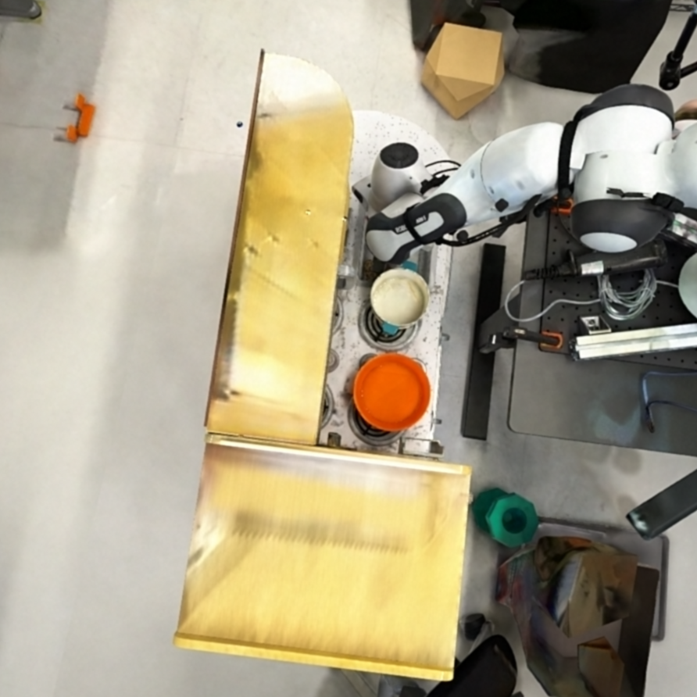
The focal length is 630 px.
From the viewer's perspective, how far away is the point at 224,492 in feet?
2.949

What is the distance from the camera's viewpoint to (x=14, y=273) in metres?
1.965

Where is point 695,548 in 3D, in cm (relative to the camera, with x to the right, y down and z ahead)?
(102.3, 59.1, 188.3)

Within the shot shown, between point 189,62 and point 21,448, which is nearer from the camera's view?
point 21,448

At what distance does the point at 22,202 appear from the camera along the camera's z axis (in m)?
1.998

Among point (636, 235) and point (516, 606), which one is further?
point (516, 606)

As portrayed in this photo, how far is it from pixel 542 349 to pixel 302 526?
22.19 inches

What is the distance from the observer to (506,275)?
1991 millimetres

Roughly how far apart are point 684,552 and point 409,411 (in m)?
1.122

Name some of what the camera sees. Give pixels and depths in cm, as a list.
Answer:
- tan polyhedron (455, 58): 190.3 cm
- orange bowl (385, 390): 134.4 cm

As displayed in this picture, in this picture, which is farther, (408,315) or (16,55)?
(16,55)

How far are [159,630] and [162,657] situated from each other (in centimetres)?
7.5

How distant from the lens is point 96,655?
5.947ft

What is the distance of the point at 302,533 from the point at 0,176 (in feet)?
5.700

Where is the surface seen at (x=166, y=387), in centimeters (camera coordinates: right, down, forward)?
(-55.6, 12.0, 192.3)

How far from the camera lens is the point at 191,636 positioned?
867mm

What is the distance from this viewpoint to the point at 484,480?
1900 millimetres

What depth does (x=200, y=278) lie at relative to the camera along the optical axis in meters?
1.973
